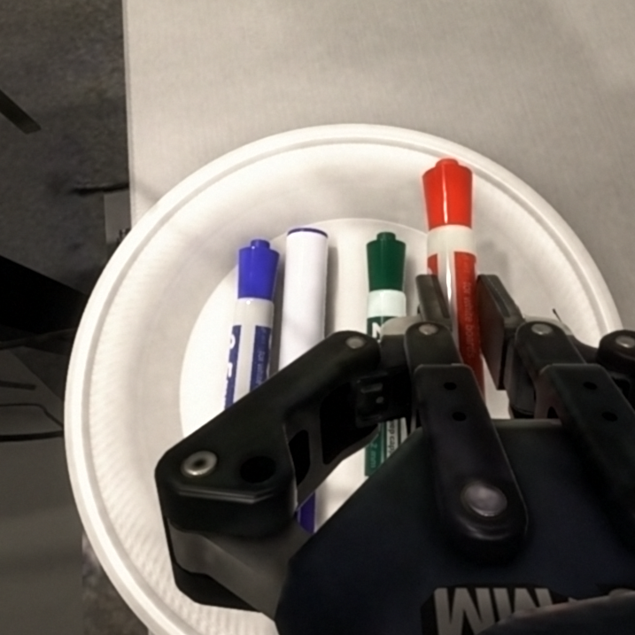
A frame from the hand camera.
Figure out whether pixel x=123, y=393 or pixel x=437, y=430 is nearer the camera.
pixel x=437, y=430
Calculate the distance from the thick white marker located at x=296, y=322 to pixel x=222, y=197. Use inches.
2.6
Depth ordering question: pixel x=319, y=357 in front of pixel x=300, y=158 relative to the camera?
yes
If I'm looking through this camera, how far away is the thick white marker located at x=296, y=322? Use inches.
8.7
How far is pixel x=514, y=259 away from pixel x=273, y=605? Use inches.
7.1
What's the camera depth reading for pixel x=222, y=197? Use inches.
9.1
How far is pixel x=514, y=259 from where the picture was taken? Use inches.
8.7
